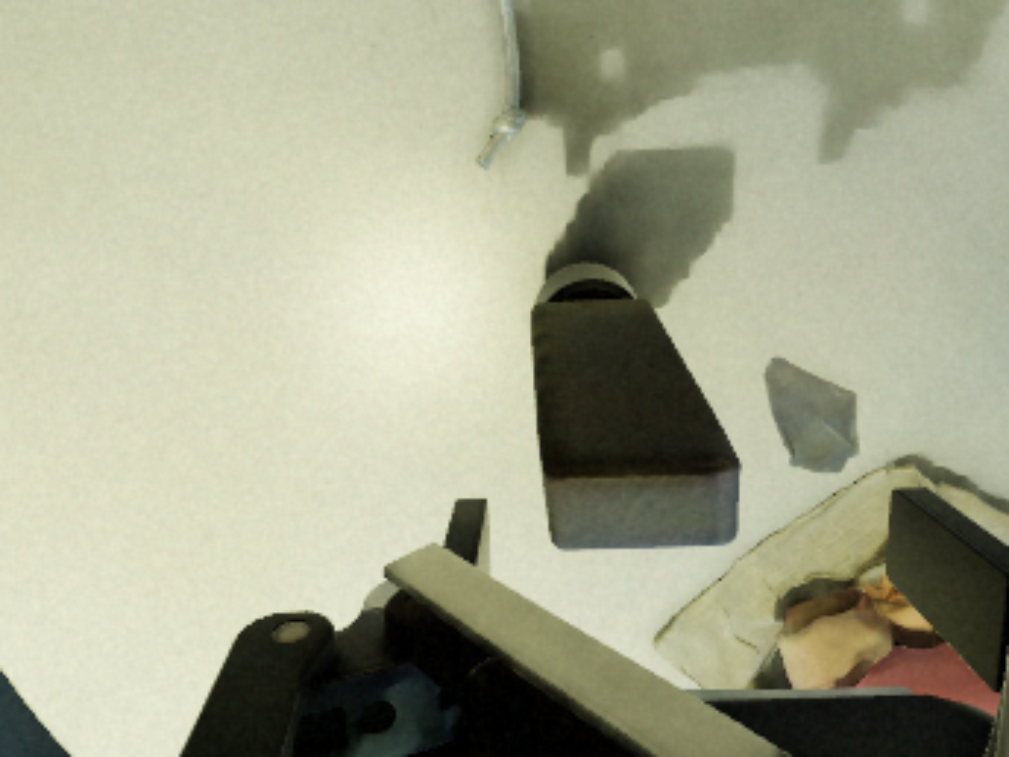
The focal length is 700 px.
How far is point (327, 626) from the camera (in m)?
0.101
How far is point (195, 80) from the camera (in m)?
0.277
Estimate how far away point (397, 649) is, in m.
0.104
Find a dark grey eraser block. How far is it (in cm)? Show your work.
Position in the image: (611, 453)
Edge pixels: (536, 430), (718, 418)
Apparent span = √((718 − 536)² + (430 − 418)²) = 182 px
Actual span ≈ 4.8 cm
Distance from the camera = focal length × actual span ÷ apparent span = 700 × 4.8 ÷ 182 = 18.5 cm
